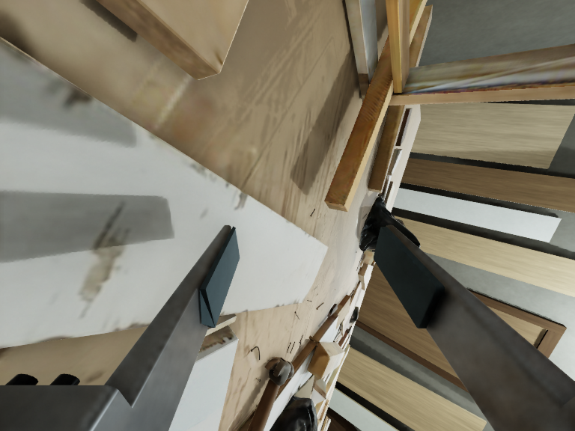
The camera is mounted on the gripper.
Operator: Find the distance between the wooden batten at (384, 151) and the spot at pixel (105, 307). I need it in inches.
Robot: 20.4 in
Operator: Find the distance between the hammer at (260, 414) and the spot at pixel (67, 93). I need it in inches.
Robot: 15.5 in
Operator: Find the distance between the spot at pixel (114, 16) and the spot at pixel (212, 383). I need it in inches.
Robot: 9.8 in
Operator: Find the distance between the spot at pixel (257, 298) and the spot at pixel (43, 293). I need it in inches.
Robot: 5.7 in
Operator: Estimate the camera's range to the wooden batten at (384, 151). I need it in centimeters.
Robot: 45.3 cm
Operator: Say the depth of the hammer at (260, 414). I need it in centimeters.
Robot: 27.8 cm
